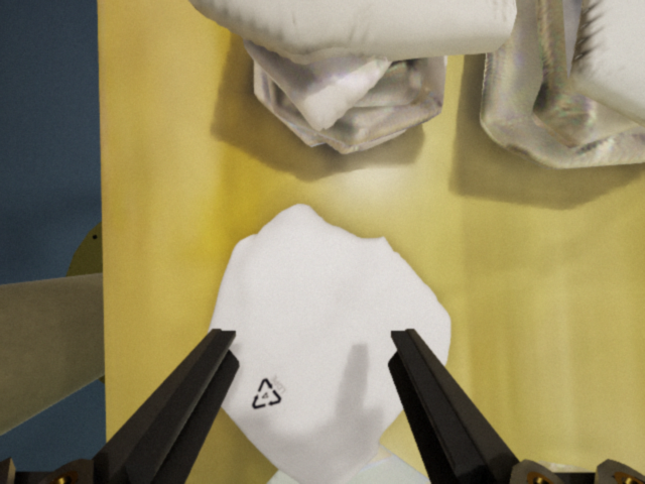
Is the spot at (x=375, y=428) farther from the camera than the spot at (x=349, y=65), or is it the other way around?
Answer:
The spot at (x=375, y=428).
Camera distance of the spot at (x=355, y=75)?
Answer:
12.3 cm.
Depth reading at the spot at (x=324, y=400)?
Answer:
15.7 cm.
Would you say the spot at (x=518, y=127) or the spot at (x=349, y=36) is farther from the camera?
Answer:
The spot at (x=518, y=127).
Is distance camera to the spot at (x=312, y=72) smaller than 7.9 cm? (yes/no)
Answer:
No.
how far between the spot at (x=375, y=428) and the spot at (x=312, y=72)
Answer:
25.2 cm.
